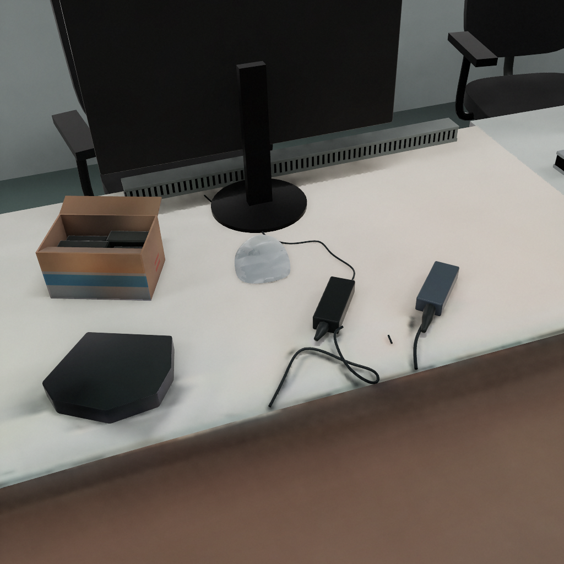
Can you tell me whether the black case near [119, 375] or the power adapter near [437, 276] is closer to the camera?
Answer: black case
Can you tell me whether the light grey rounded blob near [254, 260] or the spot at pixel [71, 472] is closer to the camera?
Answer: spot at pixel [71, 472]
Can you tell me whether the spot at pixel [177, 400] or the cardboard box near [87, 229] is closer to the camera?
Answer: spot at pixel [177, 400]
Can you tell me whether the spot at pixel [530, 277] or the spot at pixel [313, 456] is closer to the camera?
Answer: spot at pixel [313, 456]
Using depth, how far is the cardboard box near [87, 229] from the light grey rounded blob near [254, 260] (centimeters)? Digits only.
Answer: 30.9
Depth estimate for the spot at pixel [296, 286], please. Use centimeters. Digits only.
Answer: 115.3
